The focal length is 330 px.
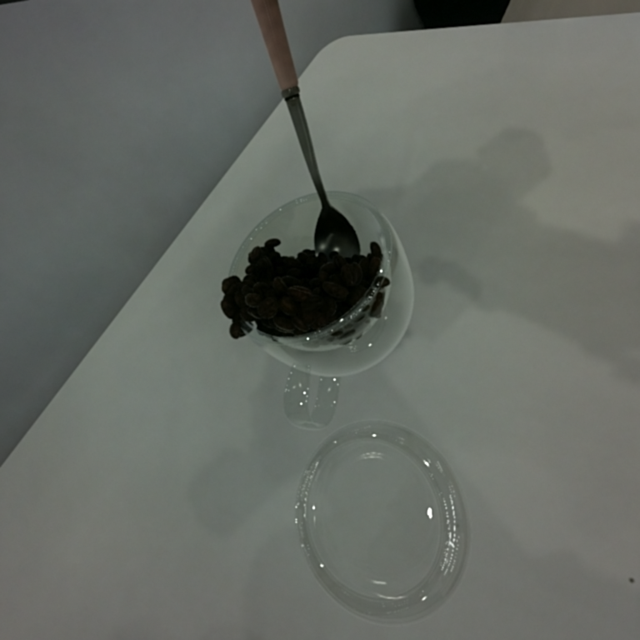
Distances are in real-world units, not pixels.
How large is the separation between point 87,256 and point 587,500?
0.406 meters

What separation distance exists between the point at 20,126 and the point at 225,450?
0.936ft

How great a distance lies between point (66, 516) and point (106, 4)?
401 mm

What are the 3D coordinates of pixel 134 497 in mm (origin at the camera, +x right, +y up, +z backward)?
(-137, -130, -243)

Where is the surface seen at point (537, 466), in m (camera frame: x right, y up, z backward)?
(0.104, -0.070, -0.158)

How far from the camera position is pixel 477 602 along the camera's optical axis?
14.7 centimetres

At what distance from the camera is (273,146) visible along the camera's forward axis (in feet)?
1.157

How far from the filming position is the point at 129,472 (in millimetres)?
254

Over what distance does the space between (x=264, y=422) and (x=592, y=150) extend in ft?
0.910

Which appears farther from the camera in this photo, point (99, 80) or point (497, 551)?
point (99, 80)

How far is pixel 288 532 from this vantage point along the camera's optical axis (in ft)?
0.625

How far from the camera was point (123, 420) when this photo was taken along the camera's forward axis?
27.8 centimetres

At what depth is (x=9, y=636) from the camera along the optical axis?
0.237 metres

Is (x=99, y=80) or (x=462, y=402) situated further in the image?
(x=99, y=80)

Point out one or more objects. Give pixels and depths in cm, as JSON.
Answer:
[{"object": "spoon", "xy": [333, 233], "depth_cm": 18.7}, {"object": "clear disc", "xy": [356, 513], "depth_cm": 17.9}, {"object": "clear coffee cup", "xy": [360, 348], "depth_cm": 15.5}]

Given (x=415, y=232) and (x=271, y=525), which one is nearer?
(x=271, y=525)

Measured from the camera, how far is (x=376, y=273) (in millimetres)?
147

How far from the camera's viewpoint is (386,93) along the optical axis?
0.314 m
